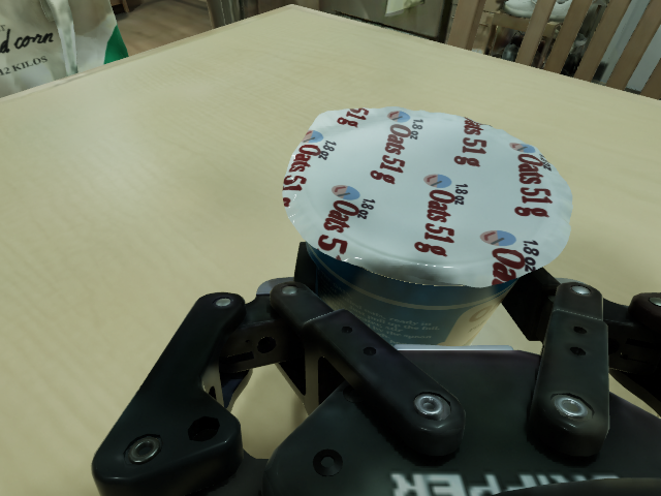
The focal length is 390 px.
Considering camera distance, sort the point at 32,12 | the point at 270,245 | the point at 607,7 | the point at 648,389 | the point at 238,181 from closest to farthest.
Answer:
the point at 648,389, the point at 270,245, the point at 238,181, the point at 607,7, the point at 32,12

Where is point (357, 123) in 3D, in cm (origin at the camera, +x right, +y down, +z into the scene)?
(1.1, -5.0, 15.9)

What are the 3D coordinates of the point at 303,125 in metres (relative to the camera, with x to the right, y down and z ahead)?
(-0.026, -0.115, 0.369)

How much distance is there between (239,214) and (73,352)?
0.425 ft

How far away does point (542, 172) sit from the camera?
137 mm

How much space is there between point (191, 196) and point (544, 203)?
24.5 centimetres

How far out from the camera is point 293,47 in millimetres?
508

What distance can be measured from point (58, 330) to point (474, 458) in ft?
0.75

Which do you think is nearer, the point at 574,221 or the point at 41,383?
the point at 41,383

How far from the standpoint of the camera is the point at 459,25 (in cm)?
63.9

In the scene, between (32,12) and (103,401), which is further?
(32,12)

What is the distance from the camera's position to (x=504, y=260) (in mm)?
107

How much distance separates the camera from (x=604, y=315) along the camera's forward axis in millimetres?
114

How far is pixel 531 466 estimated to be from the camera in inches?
2.63

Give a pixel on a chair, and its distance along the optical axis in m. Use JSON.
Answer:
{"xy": [640, 42], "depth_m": 0.540}

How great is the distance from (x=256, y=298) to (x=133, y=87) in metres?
0.41

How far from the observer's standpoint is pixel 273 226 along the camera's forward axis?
27.3 centimetres

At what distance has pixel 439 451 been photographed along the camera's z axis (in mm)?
67
